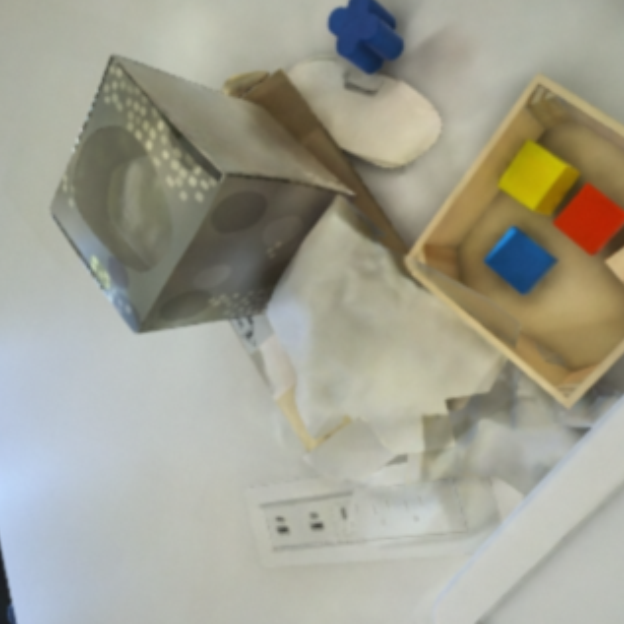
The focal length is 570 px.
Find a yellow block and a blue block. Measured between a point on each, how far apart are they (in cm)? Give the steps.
Yellow block: pixel (530, 172), depth ≈ 34.2 cm
Blue block: pixel (357, 46), depth ≈ 39.2 cm
Difference across the image ≈ 14.3 cm
Depth difference = 39.2 − 34.2 = 5.0 cm
Total distance = √(difference across the image² + depth difference²) = √(14.3² + 5.0²) = 15.1 cm
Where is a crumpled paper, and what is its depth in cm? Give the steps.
Pixel: (378, 323)
Edges: (277, 281), (445, 399)
Size in pixels = √((445 − 277)² + (399 − 281)²) = 205 px
Actual size ≈ 13.4 cm
Distance from the camera = focal length × actual size / size in pixels = 570 × 13.4 / 205 = 37.3 cm
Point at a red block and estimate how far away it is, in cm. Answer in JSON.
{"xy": [589, 227], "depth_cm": 32.9}
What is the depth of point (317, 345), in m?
0.391
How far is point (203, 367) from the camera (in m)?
0.548
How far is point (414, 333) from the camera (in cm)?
36.7
